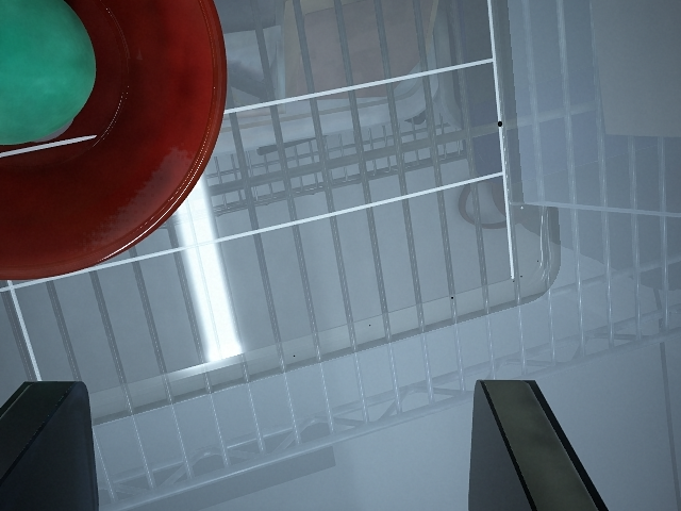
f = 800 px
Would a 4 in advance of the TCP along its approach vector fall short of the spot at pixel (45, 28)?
Yes
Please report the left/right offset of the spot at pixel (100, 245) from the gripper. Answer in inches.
Left by 3.5 in
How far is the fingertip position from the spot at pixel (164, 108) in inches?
10.3 in
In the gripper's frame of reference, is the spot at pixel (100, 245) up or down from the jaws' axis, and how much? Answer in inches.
Down by 1.1 in
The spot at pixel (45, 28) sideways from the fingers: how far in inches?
Left by 3.9 in
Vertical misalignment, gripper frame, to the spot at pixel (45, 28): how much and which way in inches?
Up by 2.2 in
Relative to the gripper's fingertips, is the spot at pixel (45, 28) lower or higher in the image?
Higher
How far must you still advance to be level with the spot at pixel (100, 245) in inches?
8.5 in
